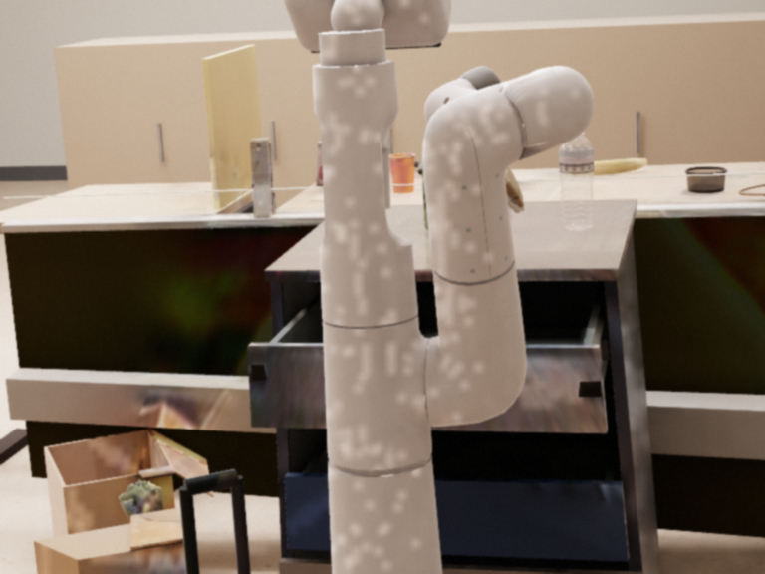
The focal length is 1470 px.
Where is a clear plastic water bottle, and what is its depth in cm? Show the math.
Position in the image: (581, 197)
Edge pixels: (560, 182), (592, 181)
Span in the image = √((592 - 560)² + (182 - 181)²) = 32 px
Actual span ≈ 5.6 cm
Depth = focal length × actual span / span in the image = 1470 × 5.6 / 32 = 257.2 cm
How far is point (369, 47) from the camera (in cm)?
200.6
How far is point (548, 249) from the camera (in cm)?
251.9
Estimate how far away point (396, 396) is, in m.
2.08
